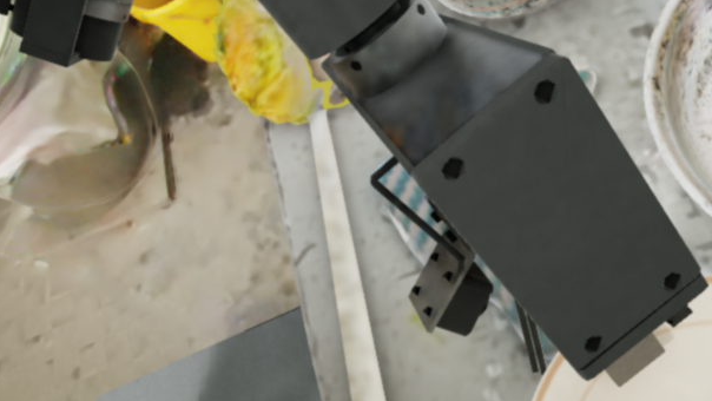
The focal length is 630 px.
1. Could you estimate how far the black chopstick at x=528, y=343 is from the camera? Write numbers in words.
fifteen inches
2. Next: the spot at pixel x=644, y=390 or the spot at pixel x=10, y=114, which is closer to the camera?
the spot at pixel x=644, y=390
3. Which of the spot at pixel x=409, y=242 and the spot at pixel x=164, y=149 is the camera farther from?
the spot at pixel x=164, y=149
4. Is the spot at pixel x=391, y=26 in front of the spot at pixel x=111, y=93, as seen from the camera?
yes
5. what depth is the spot at pixel x=558, y=104 at
Write numbers in words.
six inches
6. Using depth, how far is the black chopstick at x=528, y=343 from the spot at pixel x=391, y=26? Write numbers in words.
ten inches
